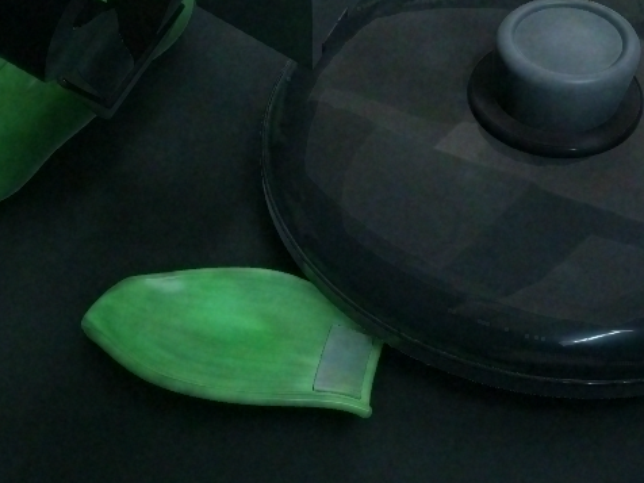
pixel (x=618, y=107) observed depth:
164 millimetres
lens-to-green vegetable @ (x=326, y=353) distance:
153 millimetres
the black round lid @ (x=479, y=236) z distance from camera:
149 millimetres
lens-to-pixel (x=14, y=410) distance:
159 millimetres
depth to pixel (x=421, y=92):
171 millimetres
